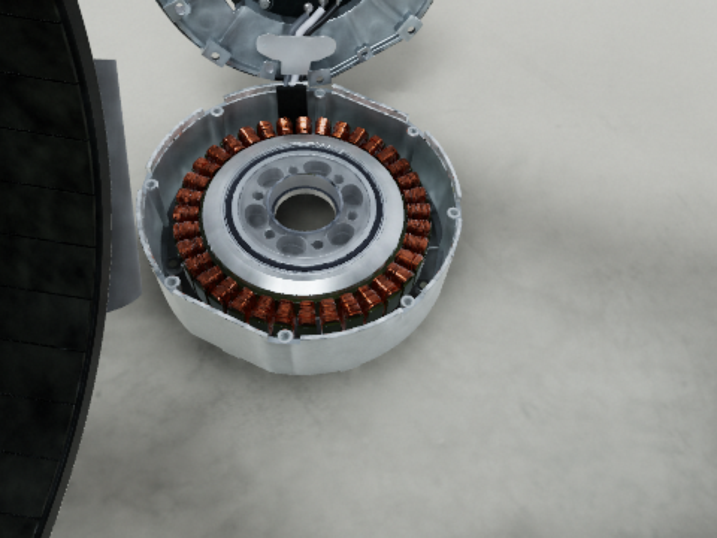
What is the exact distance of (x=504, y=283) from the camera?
205mm

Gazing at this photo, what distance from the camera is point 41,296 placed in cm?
7.0

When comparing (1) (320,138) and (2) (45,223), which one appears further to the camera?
(1) (320,138)

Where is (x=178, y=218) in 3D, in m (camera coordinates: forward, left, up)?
(0.184, 0.054, 0.015)

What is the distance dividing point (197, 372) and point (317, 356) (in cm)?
4.1

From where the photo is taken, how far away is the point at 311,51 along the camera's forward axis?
0.653 ft

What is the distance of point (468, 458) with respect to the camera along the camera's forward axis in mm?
174

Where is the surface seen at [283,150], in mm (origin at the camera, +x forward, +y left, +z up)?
(197, 24, 38)

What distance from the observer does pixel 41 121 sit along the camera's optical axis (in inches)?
2.46

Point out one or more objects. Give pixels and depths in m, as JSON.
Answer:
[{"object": "motor housing", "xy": [206, 247], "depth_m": 0.181}]

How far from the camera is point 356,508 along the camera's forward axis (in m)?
0.166

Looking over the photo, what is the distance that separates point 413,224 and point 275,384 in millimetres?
64

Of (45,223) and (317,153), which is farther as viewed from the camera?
(317,153)

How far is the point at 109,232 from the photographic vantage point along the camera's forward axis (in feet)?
0.229

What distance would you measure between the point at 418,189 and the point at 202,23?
0.273 ft

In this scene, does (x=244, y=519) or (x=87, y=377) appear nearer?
(x=87, y=377)

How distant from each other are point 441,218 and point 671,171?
0.105 metres

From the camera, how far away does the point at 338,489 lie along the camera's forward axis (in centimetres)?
16.8
